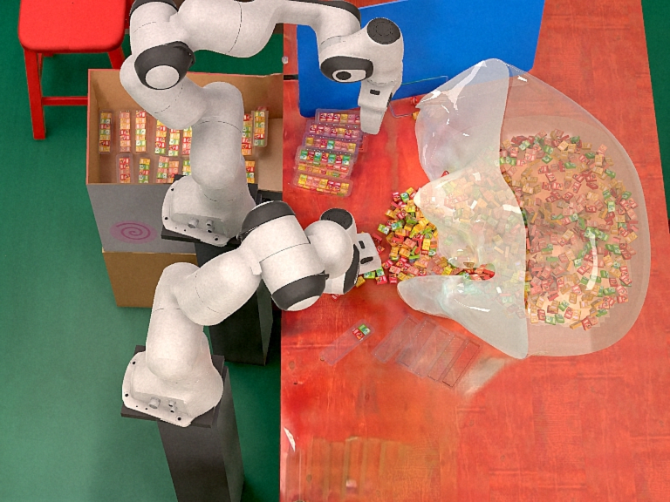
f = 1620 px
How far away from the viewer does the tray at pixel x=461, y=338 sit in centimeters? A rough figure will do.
368 cm
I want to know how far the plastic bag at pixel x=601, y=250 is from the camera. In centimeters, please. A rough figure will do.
367 cm
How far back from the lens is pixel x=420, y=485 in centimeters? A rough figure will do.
352 cm
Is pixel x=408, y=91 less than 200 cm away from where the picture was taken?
no
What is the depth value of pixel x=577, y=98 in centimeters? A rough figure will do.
401 cm
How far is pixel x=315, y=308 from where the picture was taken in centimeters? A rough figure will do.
373 cm
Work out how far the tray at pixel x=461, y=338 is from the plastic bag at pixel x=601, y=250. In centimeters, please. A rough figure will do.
38 cm
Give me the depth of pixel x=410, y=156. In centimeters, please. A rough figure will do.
393 cm
